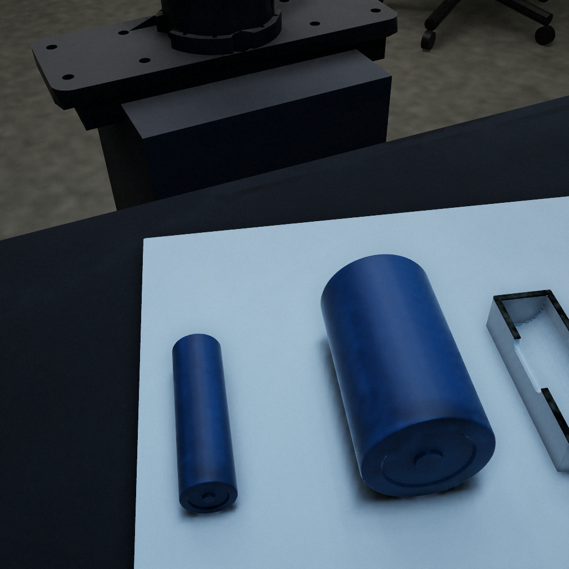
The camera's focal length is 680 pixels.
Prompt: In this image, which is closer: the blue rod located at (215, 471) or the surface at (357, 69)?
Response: The blue rod located at (215, 471).

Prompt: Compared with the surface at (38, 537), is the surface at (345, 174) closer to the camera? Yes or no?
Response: No.

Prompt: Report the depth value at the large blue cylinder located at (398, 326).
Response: 173 mm.

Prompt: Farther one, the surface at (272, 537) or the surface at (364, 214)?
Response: The surface at (364, 214).

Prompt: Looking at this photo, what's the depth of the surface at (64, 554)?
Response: 172 mm.

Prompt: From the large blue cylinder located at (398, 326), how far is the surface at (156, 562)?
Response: 83 mm.

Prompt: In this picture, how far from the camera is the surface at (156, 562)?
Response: 164 mm.

